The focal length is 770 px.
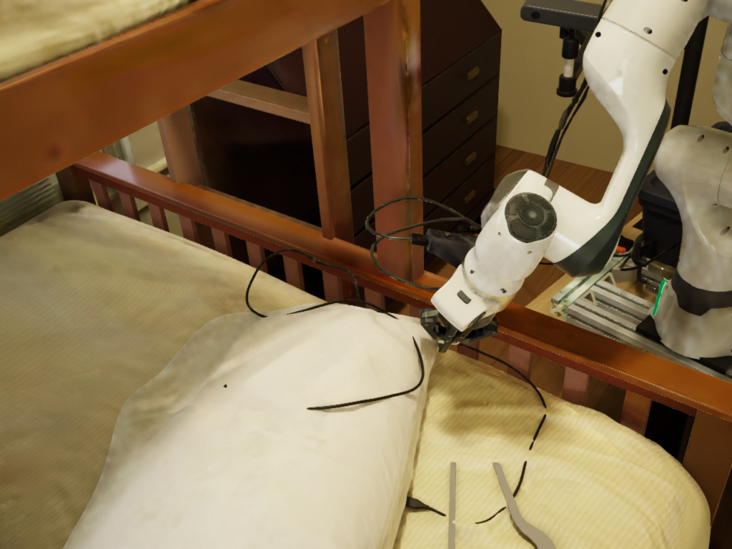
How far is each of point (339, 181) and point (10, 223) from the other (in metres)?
0.900

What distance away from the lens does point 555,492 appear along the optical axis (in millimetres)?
1089

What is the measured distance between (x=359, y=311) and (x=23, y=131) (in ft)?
2.177

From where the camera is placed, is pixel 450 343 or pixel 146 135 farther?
pixel 146 135

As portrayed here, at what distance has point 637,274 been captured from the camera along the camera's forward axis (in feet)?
4.867

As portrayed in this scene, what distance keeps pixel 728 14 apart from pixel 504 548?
74.7 centimetres

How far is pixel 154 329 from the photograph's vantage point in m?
1.417

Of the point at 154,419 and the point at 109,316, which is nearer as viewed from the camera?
the point at 154,419

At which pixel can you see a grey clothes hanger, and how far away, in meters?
(543, 538), 1.024 meters

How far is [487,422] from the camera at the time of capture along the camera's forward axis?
1.201 meters

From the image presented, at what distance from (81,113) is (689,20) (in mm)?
716

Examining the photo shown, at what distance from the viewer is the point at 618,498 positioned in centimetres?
107.8

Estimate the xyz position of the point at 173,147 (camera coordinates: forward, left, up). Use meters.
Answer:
(1.630, 0.406, 0.267)

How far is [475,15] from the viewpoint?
2.591 metres

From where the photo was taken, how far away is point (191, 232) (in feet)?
5.558

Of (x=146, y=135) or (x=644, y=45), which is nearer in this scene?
(x=644, y=45)

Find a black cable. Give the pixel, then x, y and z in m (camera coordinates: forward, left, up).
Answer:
(379, 310), at (1.254, -0.023, -0.058)

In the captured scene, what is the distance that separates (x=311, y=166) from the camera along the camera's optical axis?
6.817 ft

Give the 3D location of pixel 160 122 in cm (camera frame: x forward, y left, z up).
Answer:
(159.2, 42.3, 31.2)
